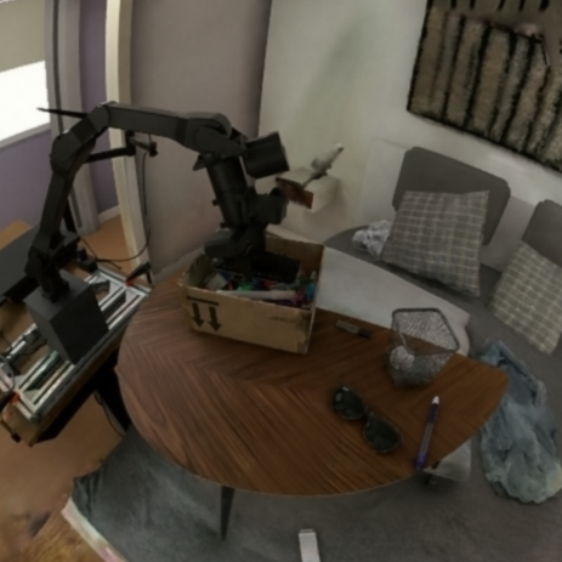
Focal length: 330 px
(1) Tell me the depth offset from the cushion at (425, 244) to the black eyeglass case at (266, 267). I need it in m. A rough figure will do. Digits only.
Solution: -0.8
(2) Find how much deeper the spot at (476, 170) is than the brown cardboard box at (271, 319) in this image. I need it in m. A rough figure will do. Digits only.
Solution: 0.9
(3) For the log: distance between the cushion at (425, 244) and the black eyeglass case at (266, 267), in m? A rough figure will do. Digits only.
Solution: 1.1
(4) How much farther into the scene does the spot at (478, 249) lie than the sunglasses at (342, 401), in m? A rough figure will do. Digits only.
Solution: 0.8
